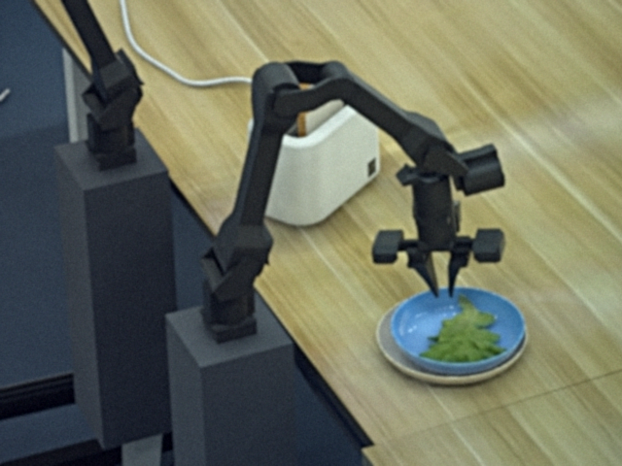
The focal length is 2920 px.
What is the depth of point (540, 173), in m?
4.608
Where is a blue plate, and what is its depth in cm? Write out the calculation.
Location: (427, 315)
Edges: (391, 330), (524, 330)
Size in the image = 524 − 391 = 133 px
True size ≈ 19.1 cm
Depth = focal length × true size ÷ size in the image = 2920 × 19.1 ÷ 133 = 419.3 cm
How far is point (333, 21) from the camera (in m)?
5.018
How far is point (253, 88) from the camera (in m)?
3.970
